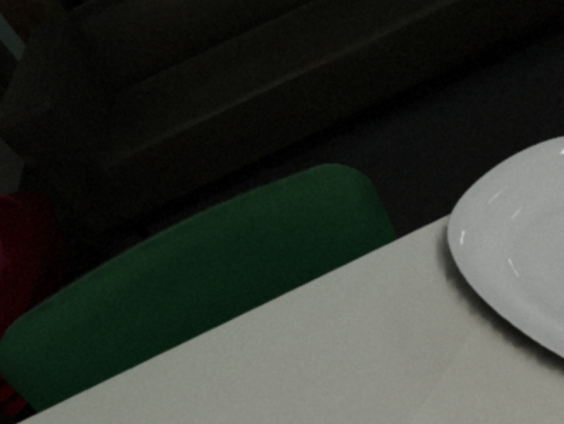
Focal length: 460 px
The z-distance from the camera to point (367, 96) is 1.5 meters.
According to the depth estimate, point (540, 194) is 0.4 meters from the camera.
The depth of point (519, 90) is 1.6 meters.
